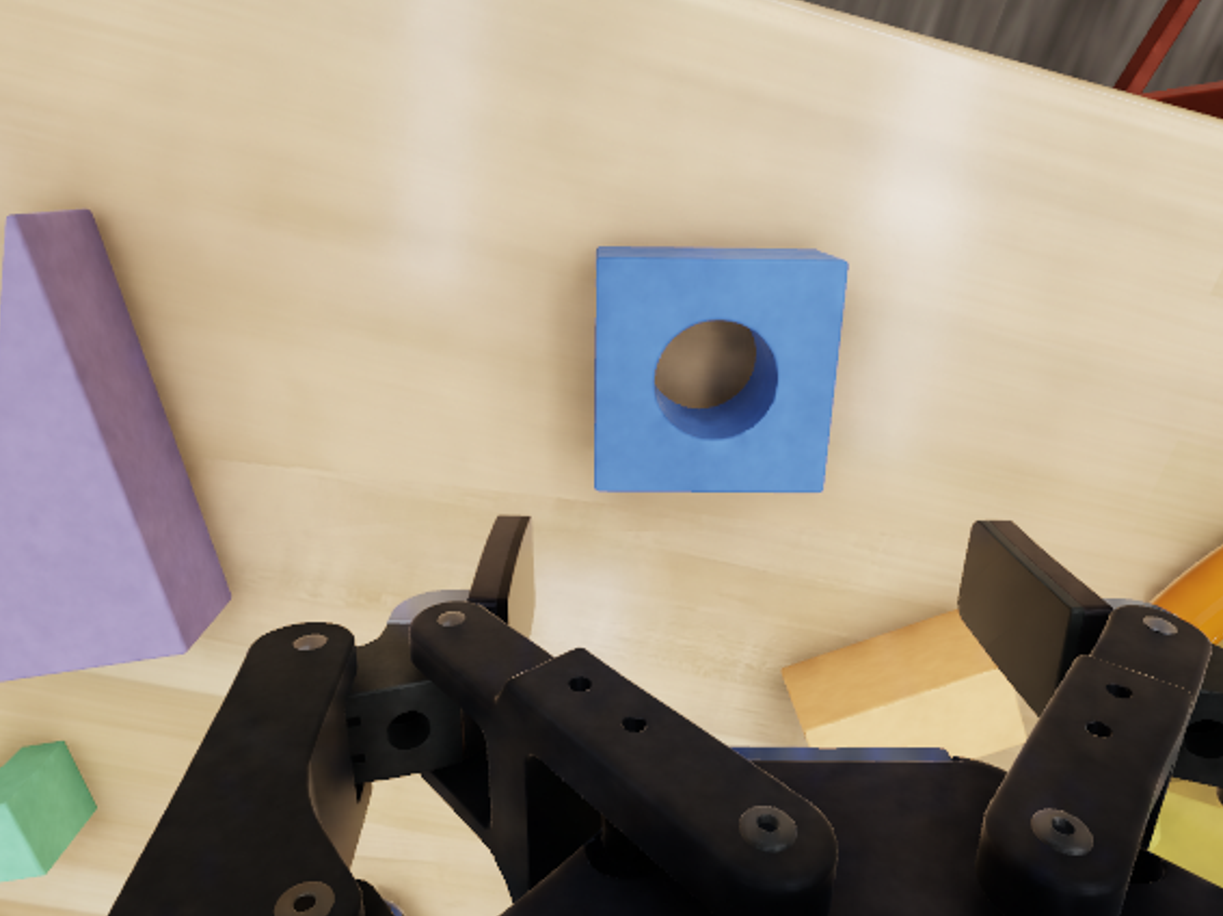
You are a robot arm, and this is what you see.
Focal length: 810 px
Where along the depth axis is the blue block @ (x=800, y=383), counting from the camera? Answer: 24.9 centimetres from the camera.
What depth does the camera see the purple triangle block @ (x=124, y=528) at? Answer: I'd estimate 25.9 centimetres.
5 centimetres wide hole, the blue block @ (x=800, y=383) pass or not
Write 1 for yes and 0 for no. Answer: 0
